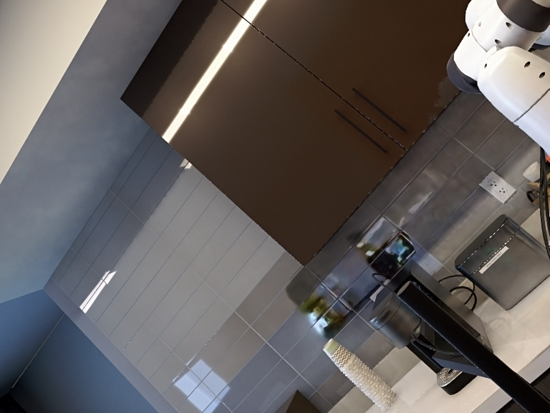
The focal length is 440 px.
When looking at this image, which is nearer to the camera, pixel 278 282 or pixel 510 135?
pixel 510 135

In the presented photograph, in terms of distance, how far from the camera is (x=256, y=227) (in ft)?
6.536

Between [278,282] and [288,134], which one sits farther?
[278,282]

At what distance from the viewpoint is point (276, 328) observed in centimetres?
201.1

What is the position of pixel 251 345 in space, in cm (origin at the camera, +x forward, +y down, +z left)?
(205.8, 65.7, 11.3)

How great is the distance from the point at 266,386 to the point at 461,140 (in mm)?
1389

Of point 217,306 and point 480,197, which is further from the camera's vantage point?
point 217,306

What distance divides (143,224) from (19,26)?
39.48 inches

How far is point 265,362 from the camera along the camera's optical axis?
204.4cm

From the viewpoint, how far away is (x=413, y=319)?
1.383m

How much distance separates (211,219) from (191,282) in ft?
1.091

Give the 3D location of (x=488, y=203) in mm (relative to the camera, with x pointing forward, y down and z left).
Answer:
(1694, -10, -830)

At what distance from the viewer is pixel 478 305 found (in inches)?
67.78

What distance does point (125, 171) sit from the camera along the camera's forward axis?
217.0cm

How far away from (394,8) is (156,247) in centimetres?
148.6

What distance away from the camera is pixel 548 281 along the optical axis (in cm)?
138.8

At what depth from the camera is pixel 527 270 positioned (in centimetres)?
142.6

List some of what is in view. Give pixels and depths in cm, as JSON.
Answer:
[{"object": "metallic grey bin", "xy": [508, 249], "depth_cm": 143.5}]
